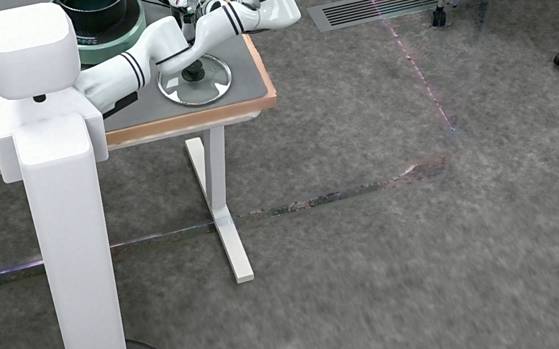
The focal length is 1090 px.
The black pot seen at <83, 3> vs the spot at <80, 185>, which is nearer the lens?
The spot at <80, 185>.
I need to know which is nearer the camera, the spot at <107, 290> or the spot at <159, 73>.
The spot at <107, 290>.
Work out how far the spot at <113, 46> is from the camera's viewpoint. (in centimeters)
288 cm.
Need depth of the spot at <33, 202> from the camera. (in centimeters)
212 cm.
